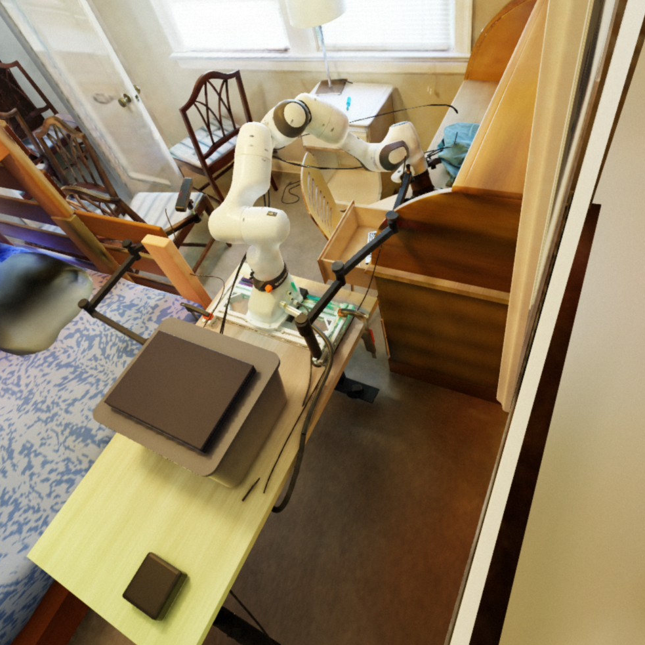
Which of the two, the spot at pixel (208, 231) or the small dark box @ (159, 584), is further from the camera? spot at pixel (208, 231)
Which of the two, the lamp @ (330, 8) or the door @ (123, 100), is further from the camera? door
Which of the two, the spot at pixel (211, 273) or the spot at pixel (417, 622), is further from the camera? spot at pixel (211, 273)
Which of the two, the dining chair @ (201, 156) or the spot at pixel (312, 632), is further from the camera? dining chair @ (201, 156)
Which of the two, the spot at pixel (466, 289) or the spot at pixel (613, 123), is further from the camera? spot at pixel (613, 123)
